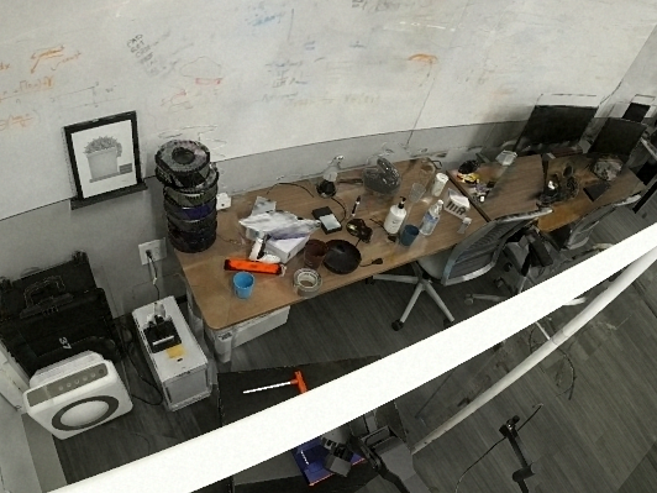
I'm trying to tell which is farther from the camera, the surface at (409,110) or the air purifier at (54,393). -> The surface at (409,110).
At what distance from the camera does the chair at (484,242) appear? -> About 6.9 ft.
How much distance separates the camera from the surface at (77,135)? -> About 4.5 ft.
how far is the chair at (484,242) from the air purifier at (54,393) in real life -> About 6.6 ft.
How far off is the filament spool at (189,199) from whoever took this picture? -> About 5.2 ft.
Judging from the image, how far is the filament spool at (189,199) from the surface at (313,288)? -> About 1.9 ft.
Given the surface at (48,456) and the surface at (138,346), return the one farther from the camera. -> The surface at (138,346).
